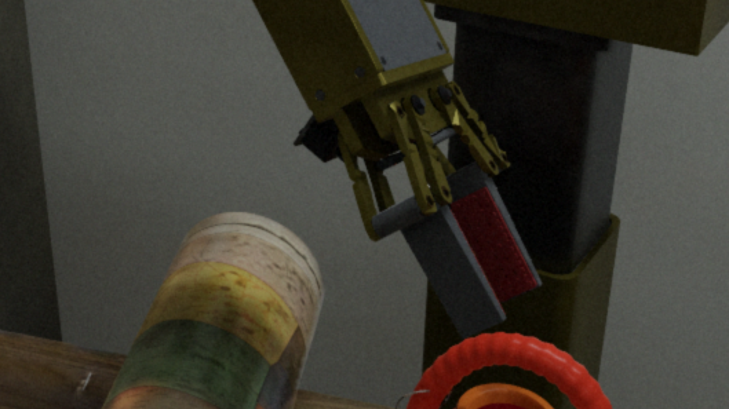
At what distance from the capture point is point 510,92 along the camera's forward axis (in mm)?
1018

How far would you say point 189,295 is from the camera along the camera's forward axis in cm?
72.0

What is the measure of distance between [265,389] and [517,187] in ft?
1.423

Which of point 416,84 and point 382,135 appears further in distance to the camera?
point 416,84

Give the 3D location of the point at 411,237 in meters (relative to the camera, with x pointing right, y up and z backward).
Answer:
(0.022, -0.015, -0.566)

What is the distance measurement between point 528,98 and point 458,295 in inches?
18.66

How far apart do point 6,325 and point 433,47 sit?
4.292 ft

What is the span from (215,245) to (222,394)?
145mm

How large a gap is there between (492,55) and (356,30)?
482mm

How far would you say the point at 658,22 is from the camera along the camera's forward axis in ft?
2.997

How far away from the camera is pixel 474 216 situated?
2.022 ft

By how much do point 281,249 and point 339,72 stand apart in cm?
25.3

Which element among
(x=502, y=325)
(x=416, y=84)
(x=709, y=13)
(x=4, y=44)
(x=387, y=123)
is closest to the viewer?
(x=387, y=123)

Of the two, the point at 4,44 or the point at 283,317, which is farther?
the point at 4,44

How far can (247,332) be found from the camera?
69.9 cm

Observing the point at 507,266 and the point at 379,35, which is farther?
the point at 507,266

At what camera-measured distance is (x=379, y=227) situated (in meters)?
0.547

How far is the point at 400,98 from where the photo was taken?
572mm

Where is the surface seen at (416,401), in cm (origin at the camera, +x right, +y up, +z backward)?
(2.7, -10.1, -62.8)

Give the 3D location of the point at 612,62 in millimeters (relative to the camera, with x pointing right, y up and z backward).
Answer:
(207, 118, -1025)

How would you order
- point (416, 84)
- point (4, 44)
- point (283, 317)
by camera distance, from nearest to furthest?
point (416, 84), point (283, 317), point (4, 44)

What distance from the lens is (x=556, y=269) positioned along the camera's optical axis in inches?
41.97

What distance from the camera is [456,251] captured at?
0.560 m
